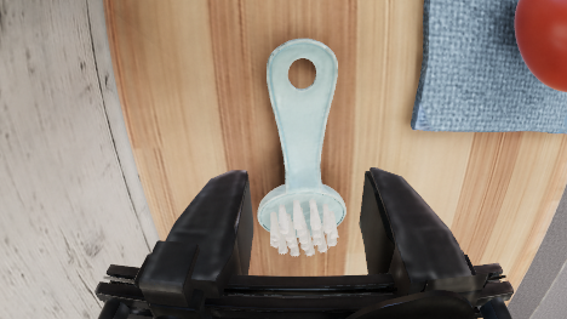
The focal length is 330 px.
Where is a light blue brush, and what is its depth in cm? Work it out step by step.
Position in the image: (316, 203)
Opposite edges: (301, 38), (301, 248)
Size in the image = 248 − 38 = 210 px
True size ≈ 8.9 cm
Depth = focal length × true size / size in the image = 330 × 8.9 / 210 = 14.0 cm
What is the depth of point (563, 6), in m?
0.075
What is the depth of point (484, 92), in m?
0.127
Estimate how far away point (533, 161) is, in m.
0.150
